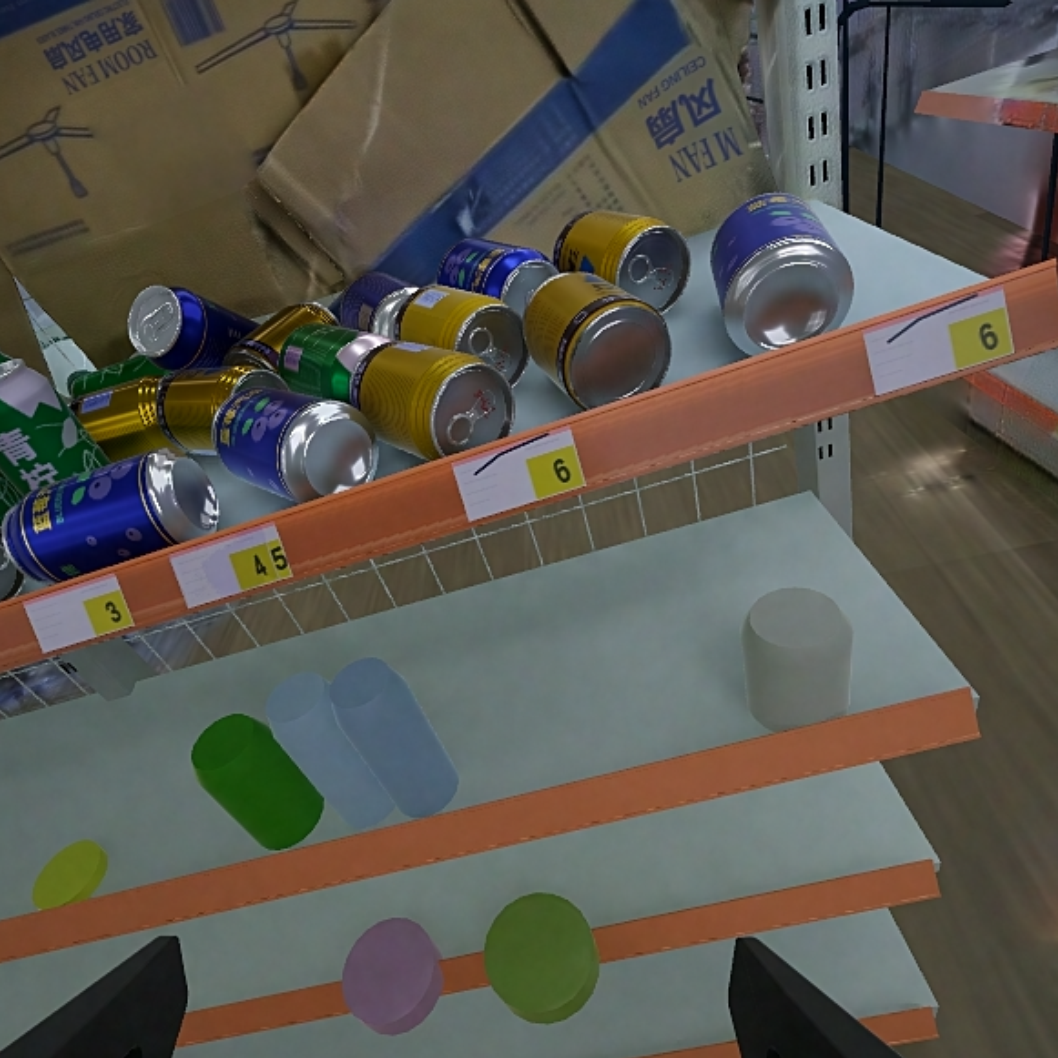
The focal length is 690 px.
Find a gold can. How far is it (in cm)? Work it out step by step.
Position in the image: (578, 350)
Opposite edges: (553, 381), (637, 297)
Size in pixels = sqrt((637 - 553)^2 + (381 - 297)^2) = 119 px
Real size: about 6.4 cm
Depth = focal length * real size / size in pixels = 690 * 6.4 / 119 = 37.1 cm
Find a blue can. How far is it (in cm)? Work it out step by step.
Position in the image: (270, 447)
Opposite edges: (283, 497), (304, 395)
Size in pixels = sqrt((304 - 283)^2 + (497 - 395)^2) = 104 px
Real size: about 6.1 cm
Depth = focal length * real size / size in pixels = 690 * 6.1 / 104 = 40.5 cm
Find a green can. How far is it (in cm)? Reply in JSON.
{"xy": [46, 452], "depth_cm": 49.2}
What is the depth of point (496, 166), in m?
0.555
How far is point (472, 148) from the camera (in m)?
0.545
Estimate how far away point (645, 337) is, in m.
0.383
